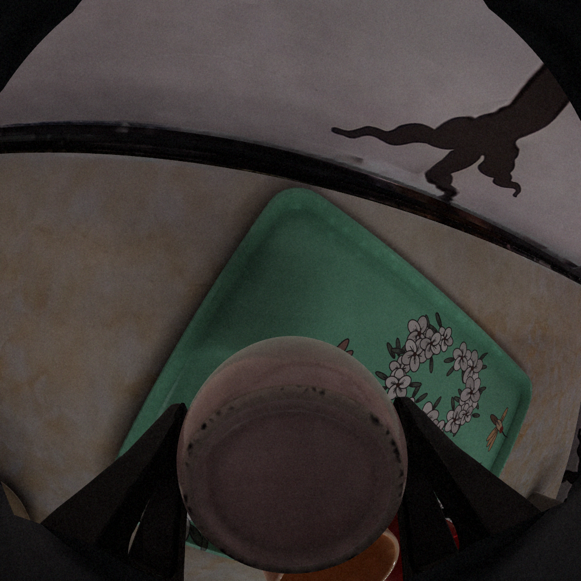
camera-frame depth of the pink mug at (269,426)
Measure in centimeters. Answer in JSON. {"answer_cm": 6.0}
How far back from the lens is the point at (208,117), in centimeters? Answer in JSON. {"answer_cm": 22.9}
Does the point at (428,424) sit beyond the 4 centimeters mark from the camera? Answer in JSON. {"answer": true}
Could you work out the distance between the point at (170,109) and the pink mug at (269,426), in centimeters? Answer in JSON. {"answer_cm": 26.6}
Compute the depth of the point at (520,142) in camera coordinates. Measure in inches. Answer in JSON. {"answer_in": 7.8}
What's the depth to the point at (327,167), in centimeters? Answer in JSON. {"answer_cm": 27.0}
